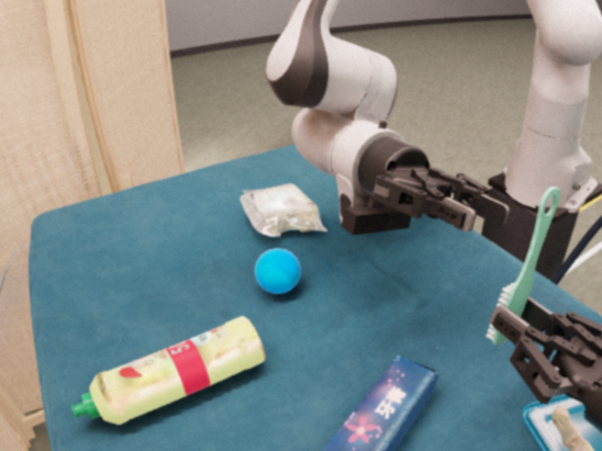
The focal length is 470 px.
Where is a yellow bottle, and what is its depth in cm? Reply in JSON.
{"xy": [242, 348], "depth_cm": 48.5}
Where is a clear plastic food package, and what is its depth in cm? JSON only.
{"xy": [282, 206], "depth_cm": 76.3}
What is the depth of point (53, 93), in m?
0.847
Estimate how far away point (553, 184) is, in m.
0.813
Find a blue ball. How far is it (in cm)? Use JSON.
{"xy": [283, 275], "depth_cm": 60.5}
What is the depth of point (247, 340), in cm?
49.1
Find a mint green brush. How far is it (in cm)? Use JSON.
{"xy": [515, 293], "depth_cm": 40.6}
